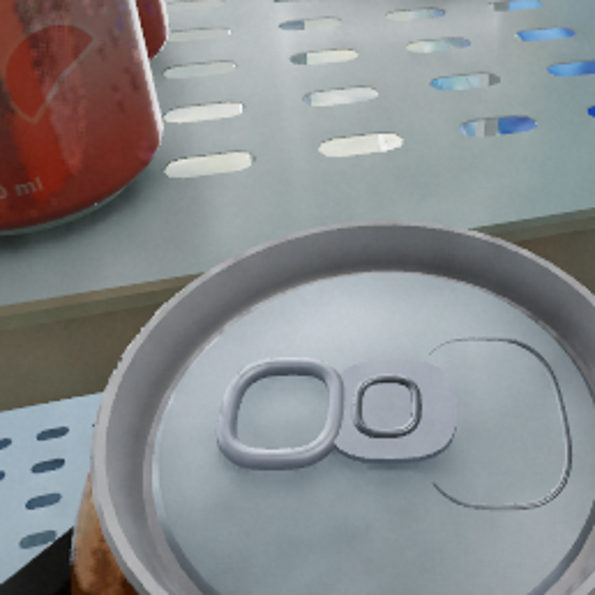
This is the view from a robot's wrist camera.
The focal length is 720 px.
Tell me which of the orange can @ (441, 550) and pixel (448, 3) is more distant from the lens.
pixel (448, 3)

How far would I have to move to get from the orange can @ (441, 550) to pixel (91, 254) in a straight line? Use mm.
about 122 mm

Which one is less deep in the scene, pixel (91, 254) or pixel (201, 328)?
pixel (201, 328)

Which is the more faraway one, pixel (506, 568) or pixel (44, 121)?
pixel (44, 121)

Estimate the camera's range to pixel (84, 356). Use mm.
about 164 mm

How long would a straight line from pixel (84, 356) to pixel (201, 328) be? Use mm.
about 84 mm

